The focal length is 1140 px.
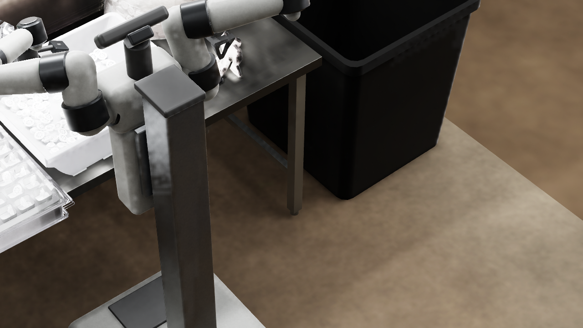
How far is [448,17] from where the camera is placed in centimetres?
359.6

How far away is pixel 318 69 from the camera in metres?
3.60

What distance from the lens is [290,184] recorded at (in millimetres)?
3794

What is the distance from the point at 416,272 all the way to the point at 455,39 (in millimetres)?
774

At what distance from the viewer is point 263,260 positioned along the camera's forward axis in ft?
12.33

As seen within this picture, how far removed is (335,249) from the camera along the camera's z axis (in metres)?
3.80

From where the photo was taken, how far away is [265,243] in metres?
3.81

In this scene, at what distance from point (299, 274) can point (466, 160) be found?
803 millimetres

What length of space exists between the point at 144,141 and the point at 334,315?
1191 millimetres

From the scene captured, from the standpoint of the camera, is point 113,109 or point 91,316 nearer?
point 113,109

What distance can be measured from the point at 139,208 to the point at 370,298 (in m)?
1.09

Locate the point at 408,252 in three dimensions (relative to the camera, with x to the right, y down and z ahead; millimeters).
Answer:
(389, 295, 3792)

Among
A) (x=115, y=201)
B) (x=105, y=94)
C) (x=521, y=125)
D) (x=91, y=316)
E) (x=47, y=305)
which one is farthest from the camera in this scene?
(x=521, y=125)

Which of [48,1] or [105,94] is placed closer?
[105,94]

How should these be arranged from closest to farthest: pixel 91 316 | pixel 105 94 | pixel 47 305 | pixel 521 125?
pixel 105 94 → pixel 91 316 → pixel 47 305 → pixel 521 125

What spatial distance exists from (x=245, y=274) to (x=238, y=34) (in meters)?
0.80

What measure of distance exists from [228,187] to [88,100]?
58.99 inches

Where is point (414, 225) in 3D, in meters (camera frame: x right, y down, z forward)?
(0.417, 0.208, 3.876)

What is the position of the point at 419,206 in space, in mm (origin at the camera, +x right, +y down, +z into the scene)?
(441, 145, 3937)

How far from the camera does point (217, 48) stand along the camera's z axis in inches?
118.43

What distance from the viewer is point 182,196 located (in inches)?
105.28

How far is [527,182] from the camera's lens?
402.2 centimetres

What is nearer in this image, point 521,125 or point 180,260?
point 180,260
